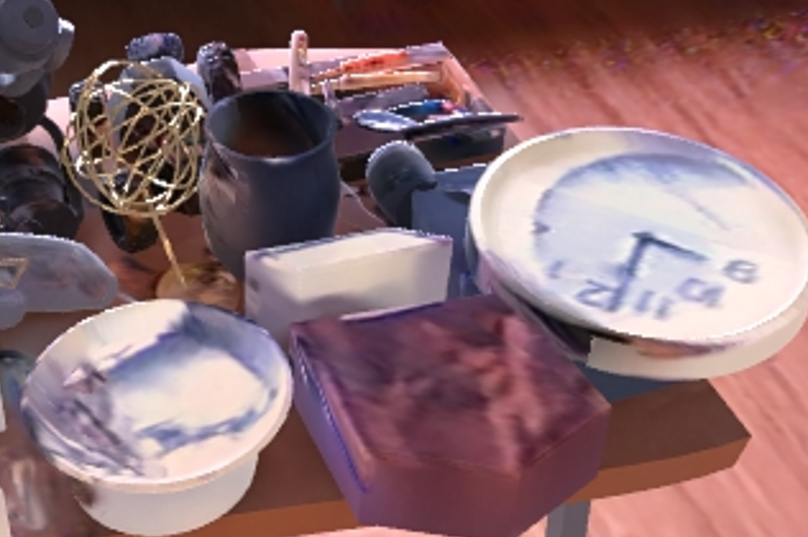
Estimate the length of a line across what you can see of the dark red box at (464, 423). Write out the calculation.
Physical span ≈ 27.9 cm
Edges: (317, 445), (608, 402)
Span in the image = √((608 - 317)² + (445 - 402)²) = 294 px
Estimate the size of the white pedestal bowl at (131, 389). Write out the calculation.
Physical span ≈ 23.1 cm
Edges: (69, 481), (263, 330)
Span in the image = √((263 - 69)² + (481 - 330)²) = 246 px
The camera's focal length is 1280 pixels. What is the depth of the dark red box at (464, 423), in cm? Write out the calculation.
Depth = focal length × physical span / span in the image = 1280 × 27.9 / 294 = 121.5 cm
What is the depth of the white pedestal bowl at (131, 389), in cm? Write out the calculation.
Depth = focal length × physical span / span in the image = 1280 × 23.1 / 246 = 120.2 cm
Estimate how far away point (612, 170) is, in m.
1.489
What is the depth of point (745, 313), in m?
1.306
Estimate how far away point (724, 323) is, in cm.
129.0
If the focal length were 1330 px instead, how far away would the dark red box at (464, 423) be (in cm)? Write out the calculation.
Depth = focal length × physical span / span in the image = 1330 × 27.9 / 294 = 126.2 cm
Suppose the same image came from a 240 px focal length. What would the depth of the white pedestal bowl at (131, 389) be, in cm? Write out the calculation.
Depth = focal length × physical span / span in the image = 240 × 23.1 / 246 = 22.5 cm
